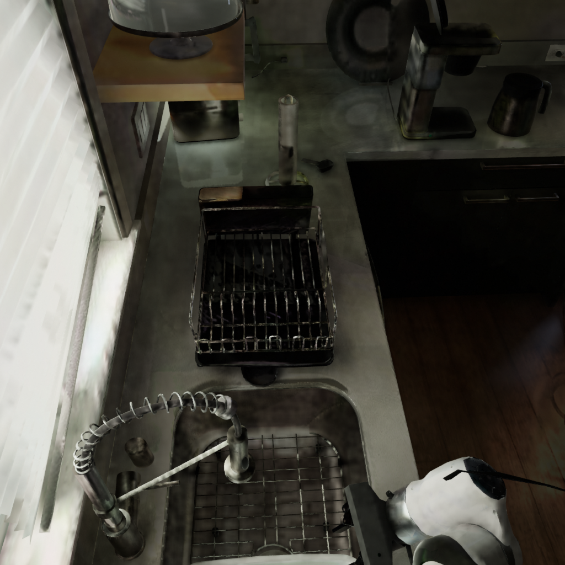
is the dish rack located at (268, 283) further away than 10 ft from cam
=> nope
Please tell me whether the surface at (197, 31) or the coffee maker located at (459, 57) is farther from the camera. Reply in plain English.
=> Looks like the coffee maker located at (459, 57).
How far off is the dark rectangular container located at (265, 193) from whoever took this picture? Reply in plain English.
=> About 4.7 ft.
